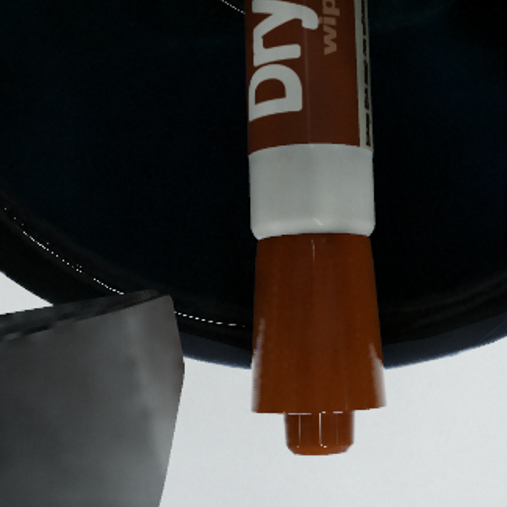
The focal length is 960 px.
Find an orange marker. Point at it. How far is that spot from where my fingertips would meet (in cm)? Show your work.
Where the fingertips would meet: at (346, 327), depth: about 9.6 cm
Orange marker: at (288, 58), depth: about 12.4 cm
Forward = object depth - fingertip depth = 12.4 - 9.6 = 2.8 cm
Right of the fingertips: about -0.8 cm
Down from the fingertips: about -3.2 cm
Total distance = sqrt(forward^2 + right^2 + down^2) = sqrt(2.8^2 + (-0.8)^2 + (-3.2)^2) = 4.3 cm
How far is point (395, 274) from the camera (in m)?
0.141
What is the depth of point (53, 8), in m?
0.146
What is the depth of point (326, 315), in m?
0.120
